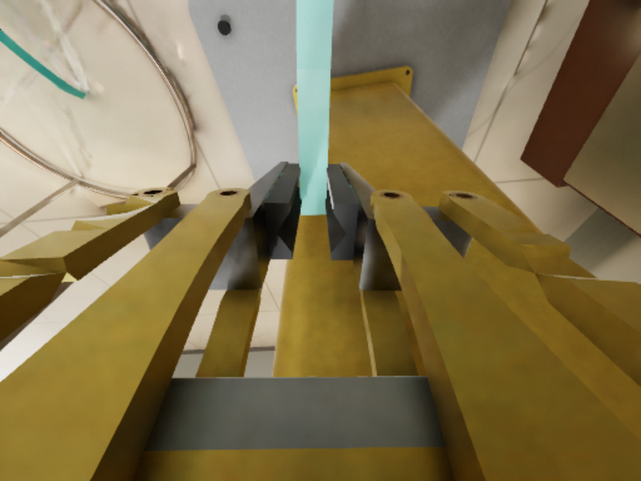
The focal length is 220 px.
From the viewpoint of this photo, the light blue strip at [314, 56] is 3.8 inches away.
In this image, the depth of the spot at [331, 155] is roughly 8.5 inches.
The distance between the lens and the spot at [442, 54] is 13.7 inches.
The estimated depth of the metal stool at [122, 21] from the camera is 13.1 inches.
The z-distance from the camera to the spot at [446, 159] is 7.3 inches.
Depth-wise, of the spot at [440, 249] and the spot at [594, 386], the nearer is the spot at [440, 249].
